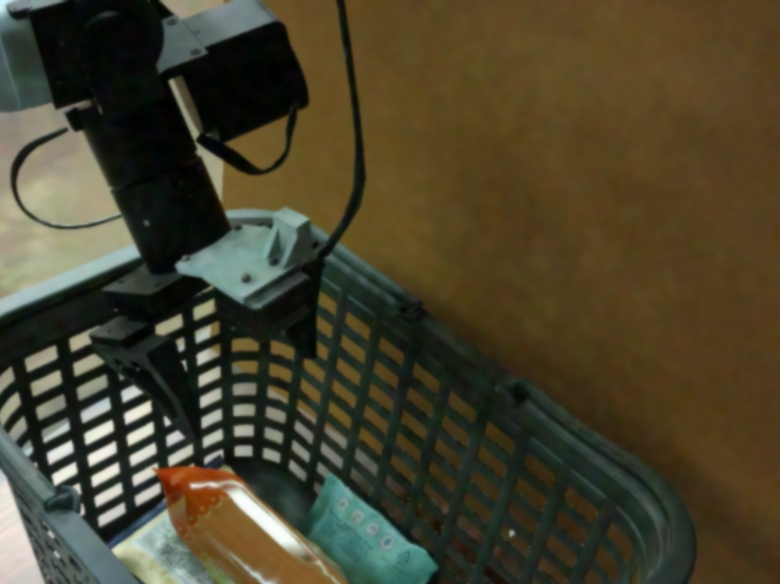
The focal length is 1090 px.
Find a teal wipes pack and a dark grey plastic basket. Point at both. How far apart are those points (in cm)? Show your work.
Teal wipes pack: at (386, 561), depth ≈ 83.4 cm
Dark grey plastic basket: at (551, 427), depth ≈ 69.7 cm
Offset across the image ≈ 15.1 cm
Depth offset = 83.4 - 69.7 = 13.7 cm
Straight-line distance = √(offset across the image² + depth offset²) = √(15.1² + 13.7²) = 20.4 cm
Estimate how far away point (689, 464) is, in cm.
79.7
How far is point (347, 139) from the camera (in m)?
0.867
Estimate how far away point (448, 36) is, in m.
0.744
